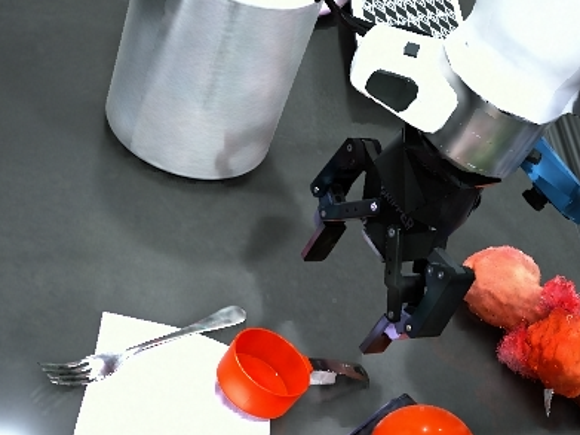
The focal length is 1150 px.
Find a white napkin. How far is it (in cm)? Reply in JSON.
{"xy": [143, 409], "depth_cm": 92.2}
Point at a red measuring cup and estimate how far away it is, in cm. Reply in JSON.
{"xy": [252, 385], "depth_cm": 92.2}
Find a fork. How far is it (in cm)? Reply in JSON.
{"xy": [111, 362], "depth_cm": 93.9}
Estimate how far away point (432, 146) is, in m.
0.740
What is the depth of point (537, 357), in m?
1.073
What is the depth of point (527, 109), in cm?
70.1
